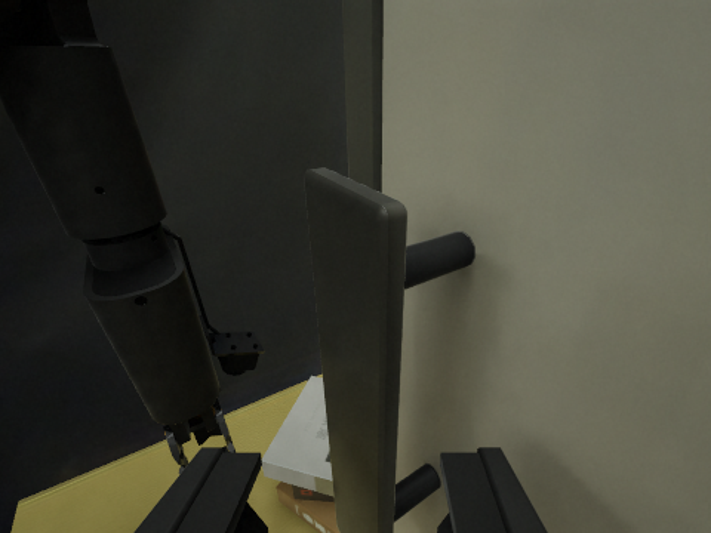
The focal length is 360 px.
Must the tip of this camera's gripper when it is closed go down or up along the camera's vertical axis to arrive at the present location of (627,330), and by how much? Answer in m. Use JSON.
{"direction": "up", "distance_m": 0.036}

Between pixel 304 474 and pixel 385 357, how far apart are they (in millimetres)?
520

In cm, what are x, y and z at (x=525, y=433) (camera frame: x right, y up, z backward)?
(4.2, -4.1, -8.6)

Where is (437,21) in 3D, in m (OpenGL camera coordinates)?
(0.018, 0.053, -0.077)

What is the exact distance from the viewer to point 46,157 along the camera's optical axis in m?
0.170

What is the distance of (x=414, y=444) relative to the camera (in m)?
0.141

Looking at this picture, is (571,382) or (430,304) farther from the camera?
(430,304)

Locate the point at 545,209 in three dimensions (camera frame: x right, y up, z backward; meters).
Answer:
(0.037, 0.011, -0.066)

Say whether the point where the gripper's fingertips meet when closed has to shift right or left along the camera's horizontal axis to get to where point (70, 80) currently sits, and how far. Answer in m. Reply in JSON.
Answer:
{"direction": "left", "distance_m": 0.116}

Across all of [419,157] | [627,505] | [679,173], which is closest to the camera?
[679,173]

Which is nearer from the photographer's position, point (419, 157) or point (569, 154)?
point (569, 154)

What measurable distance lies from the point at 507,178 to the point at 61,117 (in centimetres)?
18.3

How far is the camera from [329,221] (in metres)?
0.070

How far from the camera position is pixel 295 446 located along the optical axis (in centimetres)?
54.0

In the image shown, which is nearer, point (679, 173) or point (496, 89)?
point (679, 173)

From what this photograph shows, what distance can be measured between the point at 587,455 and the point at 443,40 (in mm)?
93

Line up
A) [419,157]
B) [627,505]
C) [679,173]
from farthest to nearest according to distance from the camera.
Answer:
[419,157], [627,505], [679,173]

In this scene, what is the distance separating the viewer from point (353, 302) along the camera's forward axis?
0.071 metres

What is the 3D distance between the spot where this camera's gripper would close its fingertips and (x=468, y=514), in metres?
0.027

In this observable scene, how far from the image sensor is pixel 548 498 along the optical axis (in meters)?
0.085

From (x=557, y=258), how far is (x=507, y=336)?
0.082ft

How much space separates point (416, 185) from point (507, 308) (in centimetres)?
4.0

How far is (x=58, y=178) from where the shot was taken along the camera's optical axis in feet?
0.570

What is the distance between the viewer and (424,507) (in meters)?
0.148

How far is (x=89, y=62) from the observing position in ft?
0.532

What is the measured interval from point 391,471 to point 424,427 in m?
0.049

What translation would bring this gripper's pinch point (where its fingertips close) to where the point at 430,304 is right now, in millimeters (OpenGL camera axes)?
(23, 36, -32)
